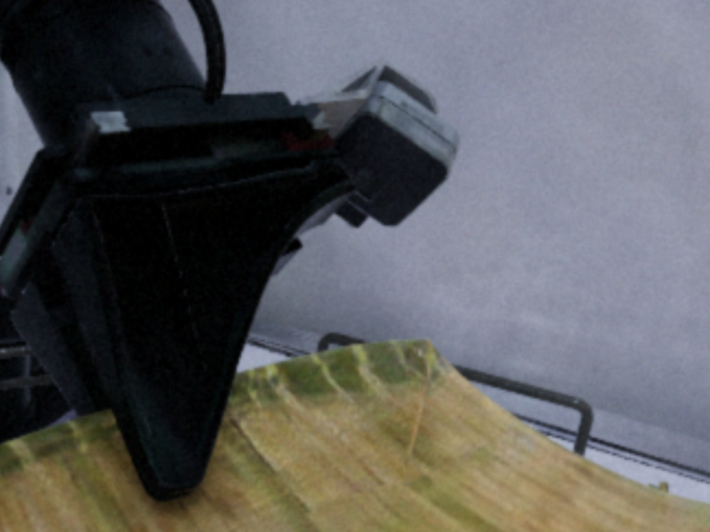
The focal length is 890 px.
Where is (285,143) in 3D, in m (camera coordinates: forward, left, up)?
(0.283, 0.022, 0.039)

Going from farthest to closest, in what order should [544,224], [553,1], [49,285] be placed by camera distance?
[544,224] → [553,1] → [49,285]

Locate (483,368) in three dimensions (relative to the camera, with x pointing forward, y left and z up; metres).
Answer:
(0.851, -0.123, -0.099)

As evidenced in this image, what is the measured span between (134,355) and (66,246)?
0.110 ft

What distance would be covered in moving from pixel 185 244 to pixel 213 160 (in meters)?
0.03

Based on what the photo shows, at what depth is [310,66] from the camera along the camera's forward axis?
32.16 inches

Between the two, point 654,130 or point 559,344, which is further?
point 559,344

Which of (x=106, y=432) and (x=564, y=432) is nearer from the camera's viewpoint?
(x=106, y=432)

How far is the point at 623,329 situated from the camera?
31.27 inches

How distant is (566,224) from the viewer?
0.78m

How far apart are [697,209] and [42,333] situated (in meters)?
0.62

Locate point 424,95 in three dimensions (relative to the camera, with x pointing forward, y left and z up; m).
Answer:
(0.330, -0.026, 0.064)

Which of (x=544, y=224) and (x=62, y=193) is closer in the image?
(x=62, y=193)

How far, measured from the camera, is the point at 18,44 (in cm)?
29.1

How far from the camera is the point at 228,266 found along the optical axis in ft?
0.88

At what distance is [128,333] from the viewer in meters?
0.23

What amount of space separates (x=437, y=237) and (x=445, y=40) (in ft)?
0.59

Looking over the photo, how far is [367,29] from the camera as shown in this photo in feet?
2.59

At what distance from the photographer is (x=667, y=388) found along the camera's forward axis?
798 millimetres

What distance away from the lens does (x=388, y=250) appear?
33.27 inches

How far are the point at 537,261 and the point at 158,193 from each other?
597 mm

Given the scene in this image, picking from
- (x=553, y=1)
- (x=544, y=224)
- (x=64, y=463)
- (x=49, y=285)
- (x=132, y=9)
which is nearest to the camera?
(x=64, y=463)

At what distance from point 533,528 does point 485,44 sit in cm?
57.2
